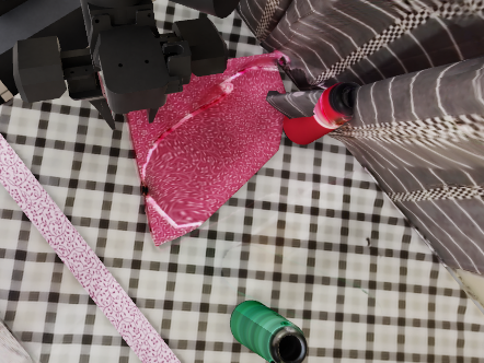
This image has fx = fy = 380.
From where this photo was taken, how far away is the red thread cone seen at (298, 132) in millimeters? Just the number.
444
Please report the distance between the lens and the green cylinder seen at (274, 343). Measure in millimeters. Just the number.
324
Can I get the width of the green cylinder seen at (274, 343) in millimeters? Just the number.
43
Not the pixel distance, the real one: how far is the red thread cone seen at (298, 132) from the green cylinder seen at (274, 343) in millimeters? Just the number.
237
